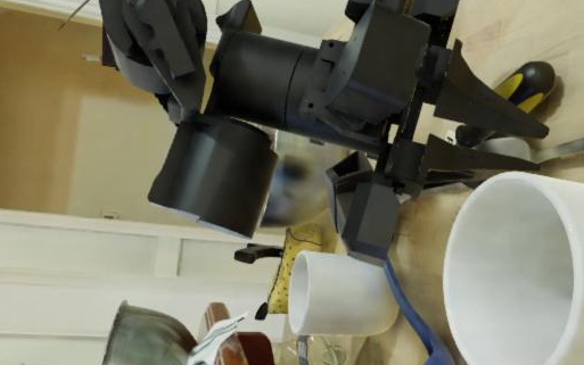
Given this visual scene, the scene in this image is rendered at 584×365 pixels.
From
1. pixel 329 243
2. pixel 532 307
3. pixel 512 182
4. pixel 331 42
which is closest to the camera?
pixel 512 182

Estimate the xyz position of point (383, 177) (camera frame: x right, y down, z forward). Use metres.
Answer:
(0.056, -0.003, 0.296)

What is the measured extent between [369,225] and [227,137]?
0.324 feet

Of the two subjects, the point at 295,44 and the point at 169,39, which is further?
the point at 295,44

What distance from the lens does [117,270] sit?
6.640 ft

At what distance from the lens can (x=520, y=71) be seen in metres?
0.304

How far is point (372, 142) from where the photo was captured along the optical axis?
285 mm

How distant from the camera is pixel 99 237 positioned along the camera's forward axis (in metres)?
2.016

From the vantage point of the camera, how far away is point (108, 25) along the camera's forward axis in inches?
11.16

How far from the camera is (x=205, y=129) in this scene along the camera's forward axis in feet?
0.984

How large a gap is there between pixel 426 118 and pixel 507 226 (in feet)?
0.904

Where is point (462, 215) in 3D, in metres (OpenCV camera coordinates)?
(0.077, 0.015, 0.216)

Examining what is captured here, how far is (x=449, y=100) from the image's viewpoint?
0.997 ft

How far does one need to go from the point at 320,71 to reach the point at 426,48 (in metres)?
0.068

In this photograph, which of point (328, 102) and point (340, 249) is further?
point (340, 249)

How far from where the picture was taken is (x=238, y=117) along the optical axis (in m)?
0.328

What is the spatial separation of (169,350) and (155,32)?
1.885 ft
